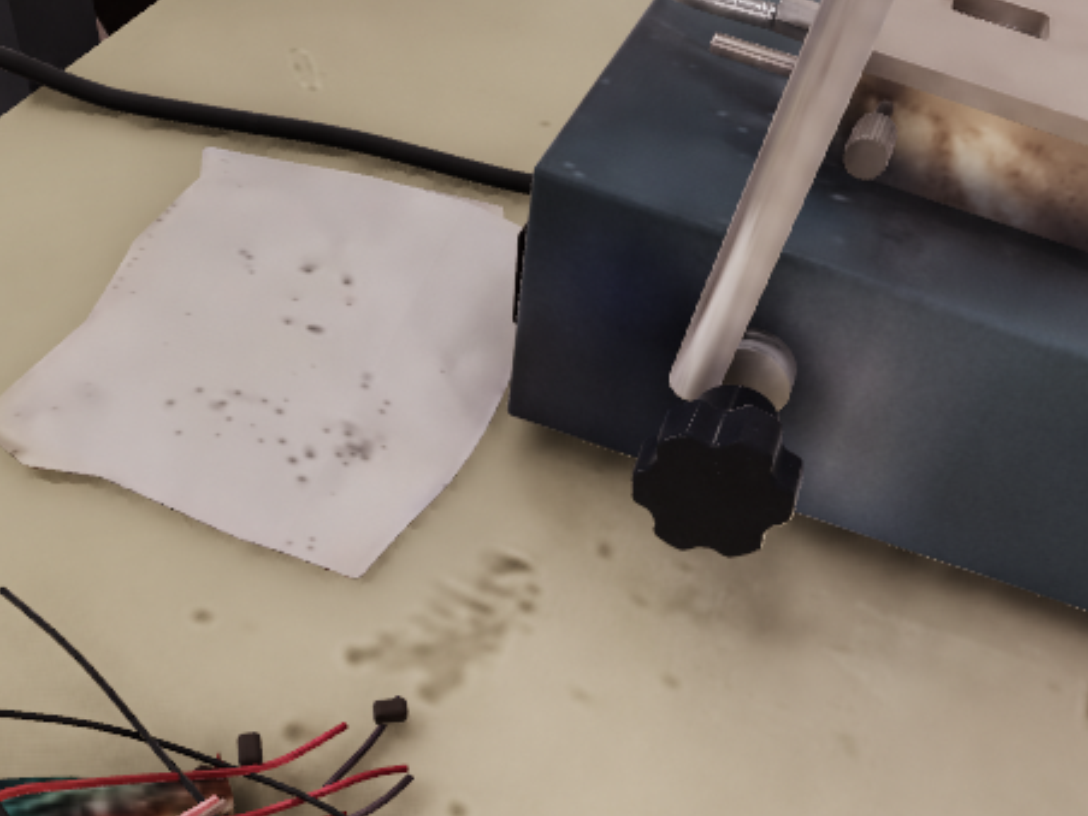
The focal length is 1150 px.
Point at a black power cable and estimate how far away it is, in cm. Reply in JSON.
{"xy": [485, 176], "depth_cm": 31.9}
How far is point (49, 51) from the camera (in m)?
0.451
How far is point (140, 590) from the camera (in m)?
0.217
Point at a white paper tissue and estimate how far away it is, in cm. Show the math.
Location: (338, 345)
Edge pixels: (111, 283), (493, 416)
Size in pixels = sqrt((493 - 111)^2 + (416 - 283)^2) = 404 px
Real size: about 9.4 cm
Depth = focal length * real size / size in pixels = 1150 * 9.4 / 404 = 26.8 cm
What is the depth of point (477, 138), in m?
0.339
